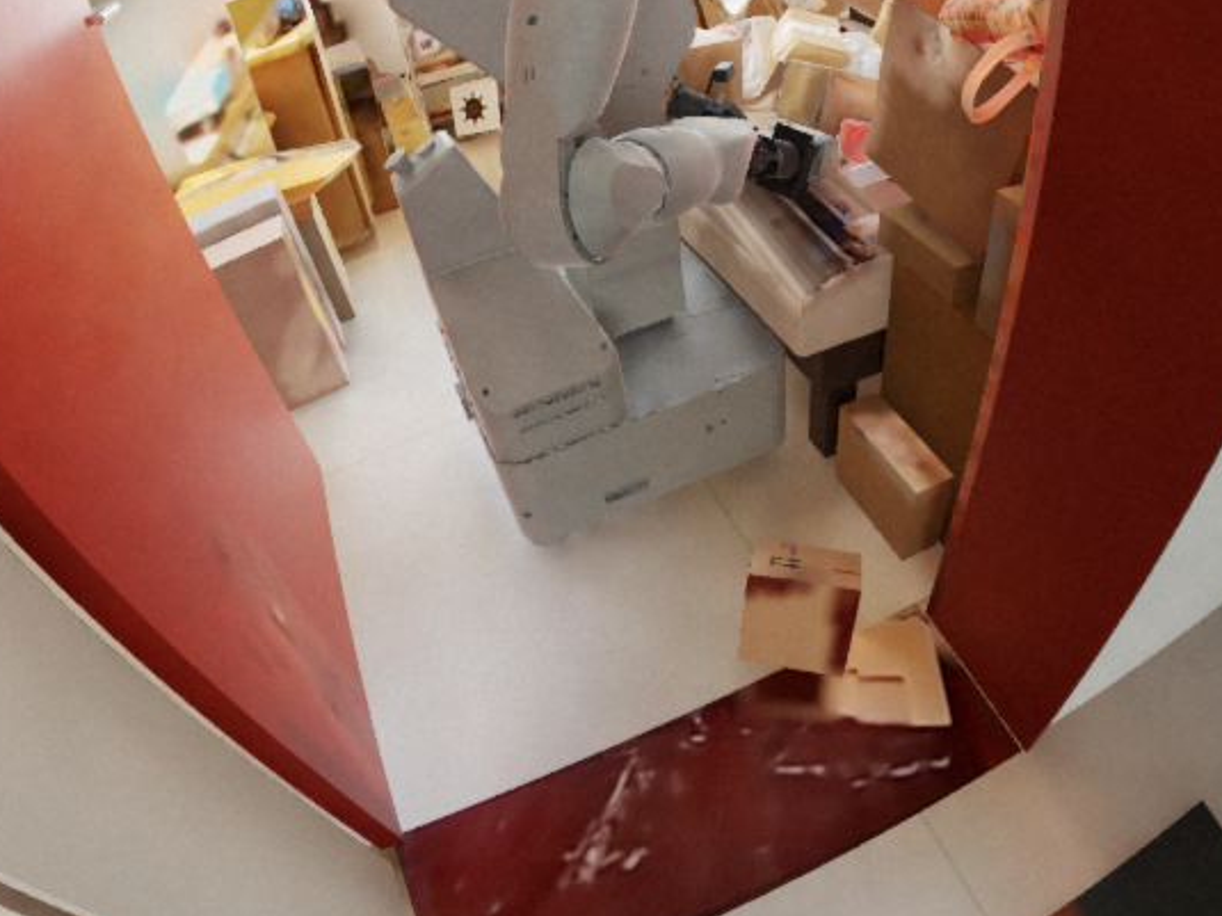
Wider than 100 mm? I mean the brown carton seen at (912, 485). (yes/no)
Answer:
yes
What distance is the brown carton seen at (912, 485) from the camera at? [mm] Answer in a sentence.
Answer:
The distance between the camera and the brown carton seen at (912, 485) comes out to 1134 mm.
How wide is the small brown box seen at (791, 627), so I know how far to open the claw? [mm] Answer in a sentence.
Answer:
To fit around the small brown box seen at (791, 627), the fingers should spread 152 mm.
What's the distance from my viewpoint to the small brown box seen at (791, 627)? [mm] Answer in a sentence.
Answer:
From the viewpoint of this photo, the small brown box seen at (791, 627) is 1053 mm away.
